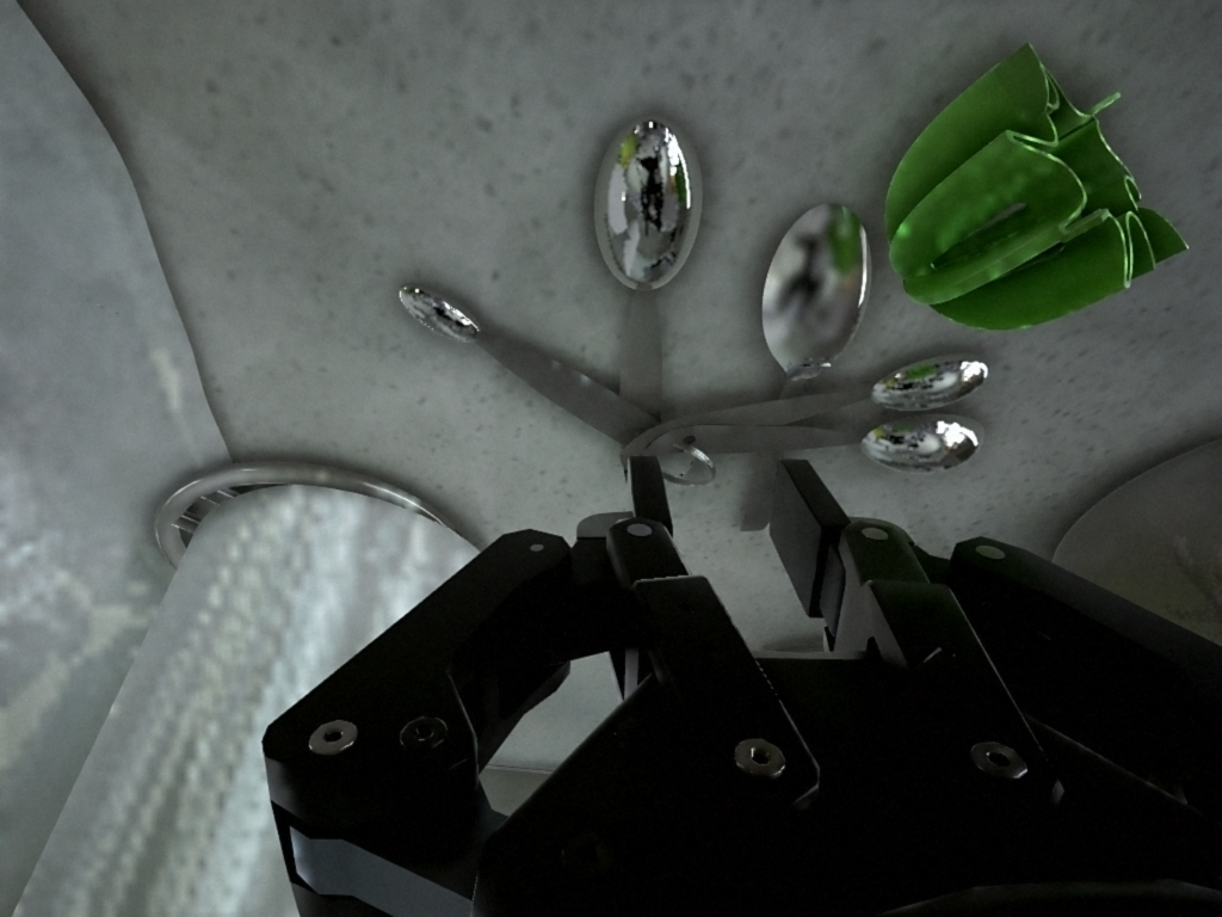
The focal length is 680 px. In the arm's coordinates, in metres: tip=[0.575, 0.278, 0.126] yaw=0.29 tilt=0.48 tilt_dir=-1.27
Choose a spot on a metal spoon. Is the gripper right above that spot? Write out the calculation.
Metal spoon: pixel (818, 252)
Spot straight below the gripper: (686, 306)
Offset right in the picture ≈ 0.034 m
Offset up in the picture ≈ 0.025 m
Picture right, in the arm's axes = (cos(yaw), sin(yaw)) = (cos(0.29), sin(0.29)) = (0.958, 0.286)
Picture up, in the arm's axes = (-sin(yaw), cos(yaw)) = (-0.286, 0.958)
Move = offset right * picture right + offset up * picture up = 0.034 * (0.958, 0.286) + 0.025 * (-0.286, 0.958) = (0.025, 0.034) m
Goal = tip + move = (0.575, 0.278) + (0.025, 0.034) = (0.600, 0.312) m
Distance to move = sqrt(0.025^2 + 0.034^2) = 0.042 m
Lined up (within 0.02 m)? 0.042 >= 0.02, so no
